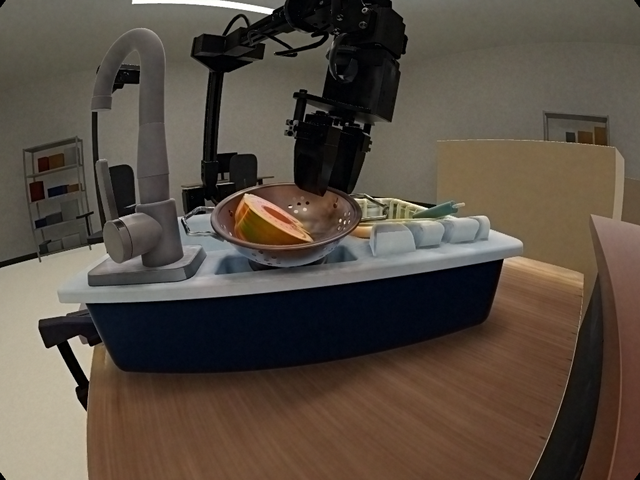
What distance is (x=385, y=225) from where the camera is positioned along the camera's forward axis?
0.189m

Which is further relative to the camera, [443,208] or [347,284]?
[443,208]

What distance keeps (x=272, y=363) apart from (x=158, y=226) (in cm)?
12.1

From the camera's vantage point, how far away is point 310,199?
21.8 centimetres

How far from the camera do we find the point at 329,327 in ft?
0.581

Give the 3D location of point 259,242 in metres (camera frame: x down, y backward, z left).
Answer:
(0.002, -0.145, 0.033)

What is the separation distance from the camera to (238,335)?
16.6 centimetres

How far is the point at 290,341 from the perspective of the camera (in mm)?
175

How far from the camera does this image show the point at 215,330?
6.38 inches

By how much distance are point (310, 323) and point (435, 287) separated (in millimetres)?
93

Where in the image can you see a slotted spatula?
[438, 210]

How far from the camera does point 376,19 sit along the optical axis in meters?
0.136

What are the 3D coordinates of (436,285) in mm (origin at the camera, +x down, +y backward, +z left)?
(33, -184, -85)

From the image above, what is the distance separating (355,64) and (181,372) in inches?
9.95

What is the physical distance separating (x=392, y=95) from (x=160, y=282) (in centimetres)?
19.8

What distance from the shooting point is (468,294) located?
19.5 cm

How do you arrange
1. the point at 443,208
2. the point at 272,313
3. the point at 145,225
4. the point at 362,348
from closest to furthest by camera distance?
1. the point at 145,225
2. the point at 272,313
3. the point at 362,348
4. the point at 443,208

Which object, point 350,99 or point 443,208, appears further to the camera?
point 443,208

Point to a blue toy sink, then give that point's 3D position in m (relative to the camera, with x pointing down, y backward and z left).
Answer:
[167, 305], at (0.042, -0.151, 0.096)
